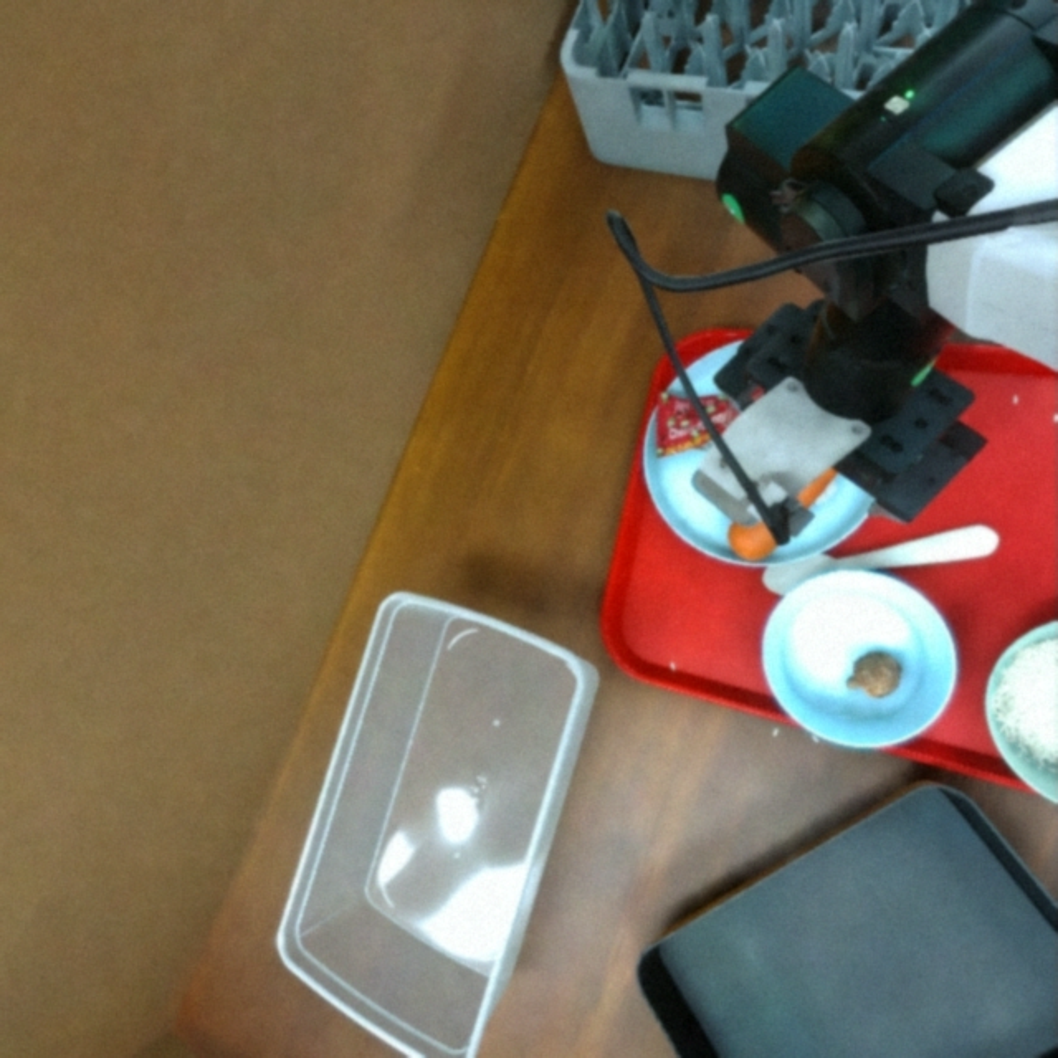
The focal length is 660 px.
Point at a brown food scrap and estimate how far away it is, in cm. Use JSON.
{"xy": [868, 675], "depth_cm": 46.2}
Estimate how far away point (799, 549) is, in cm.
51.4
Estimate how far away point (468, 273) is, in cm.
66.8
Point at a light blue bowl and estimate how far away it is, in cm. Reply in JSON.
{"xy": [812, 663], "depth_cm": 50.2}
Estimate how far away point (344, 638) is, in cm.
67.1
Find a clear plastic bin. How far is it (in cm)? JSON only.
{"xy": [432, 771], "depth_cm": 60.8}
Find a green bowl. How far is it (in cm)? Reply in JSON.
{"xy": [1032, 772], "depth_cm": 42.8}
